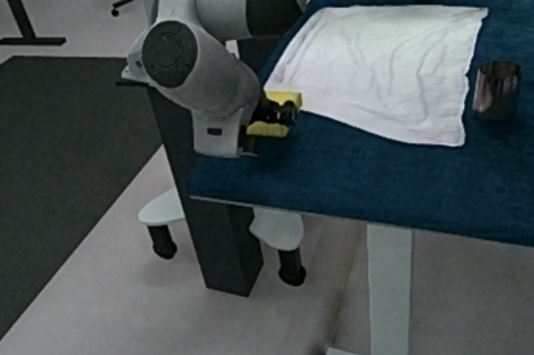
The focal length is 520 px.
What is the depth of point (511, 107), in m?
0.82
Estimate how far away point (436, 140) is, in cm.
82.3
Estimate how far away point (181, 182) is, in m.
1.35
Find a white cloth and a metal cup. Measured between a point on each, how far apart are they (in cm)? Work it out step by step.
White cloth: at (411, 80), depth ~ 98.6 cm
Metal cup: at (497, 87), depth ~ 80.4 cm
Gap across the image ~ 7.3 cm
Depth gap = 98.6 - 80.4 = 18.2 cm
Distance = sqrt(gap across the image**2 + depth gap**2) = sqrt(7.3**2 + 18.2**2) = 19.6 cm
